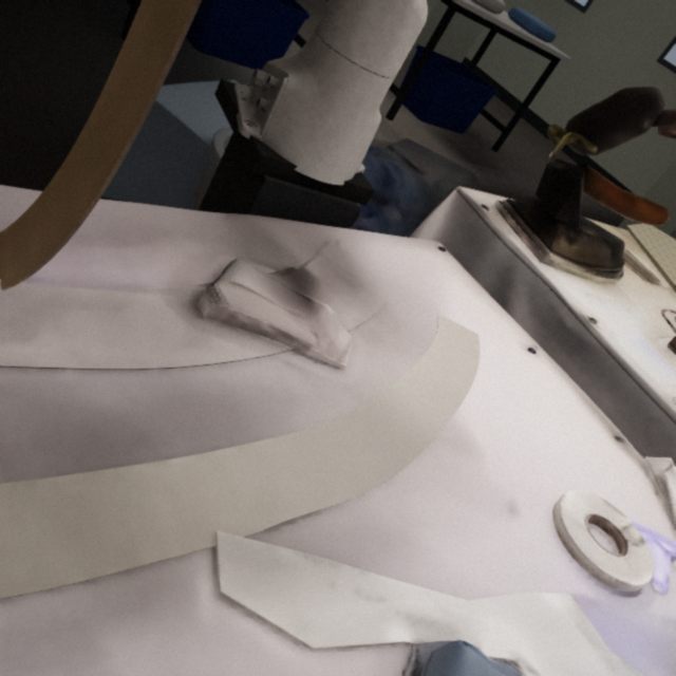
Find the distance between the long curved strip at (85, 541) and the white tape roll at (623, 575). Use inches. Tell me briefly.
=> Looks like 16.3 in.
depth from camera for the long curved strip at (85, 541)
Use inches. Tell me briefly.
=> The long curved strip at (85, 541) sits about 13.9 in away.
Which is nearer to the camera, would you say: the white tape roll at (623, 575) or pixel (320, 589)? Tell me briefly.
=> Pixel (320, 589), I think.
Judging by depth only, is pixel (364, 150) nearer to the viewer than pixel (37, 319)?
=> no
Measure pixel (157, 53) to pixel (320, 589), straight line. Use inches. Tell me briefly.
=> Best guess: 12.0 in.
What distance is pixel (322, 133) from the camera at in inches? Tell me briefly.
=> About 32.0 in.
